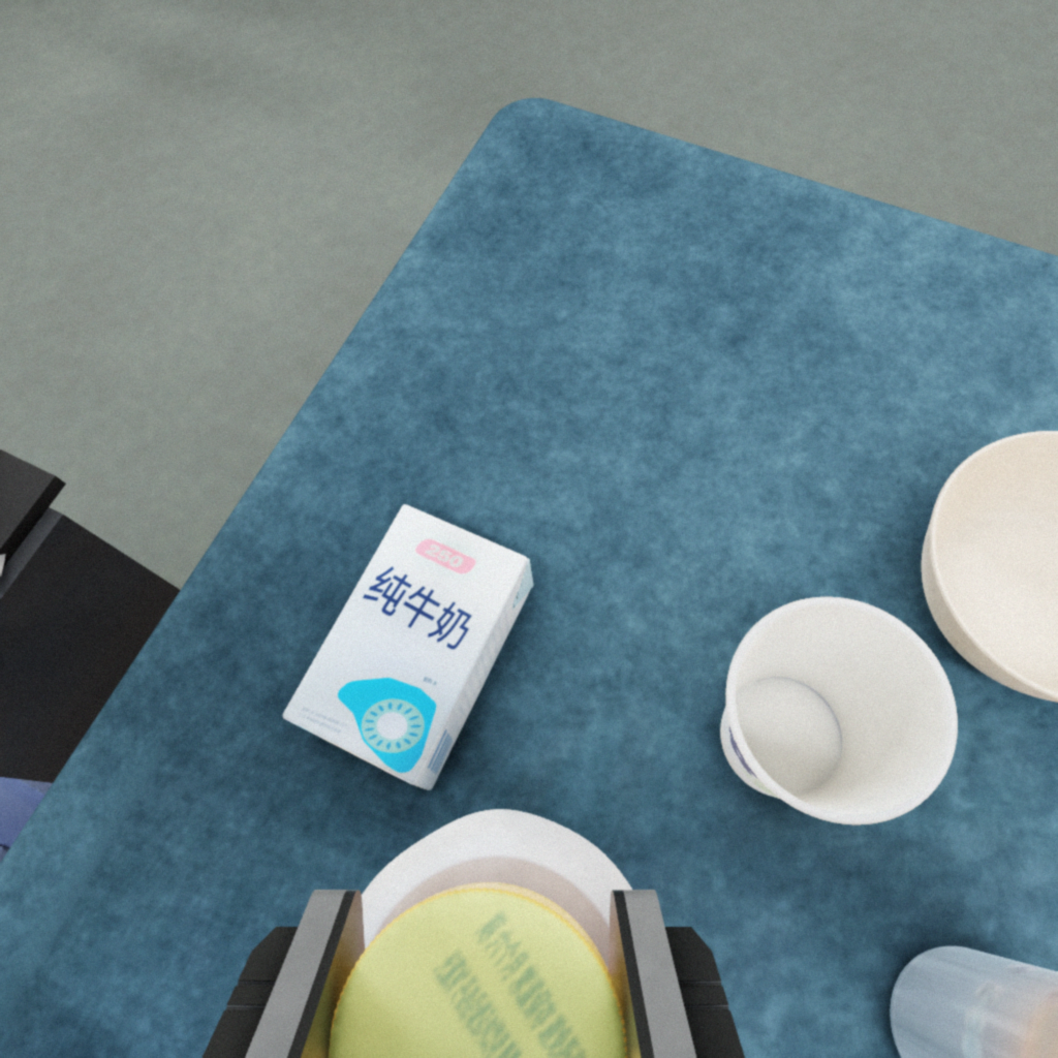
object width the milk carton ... 71 mm.
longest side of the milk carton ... 106 mm.
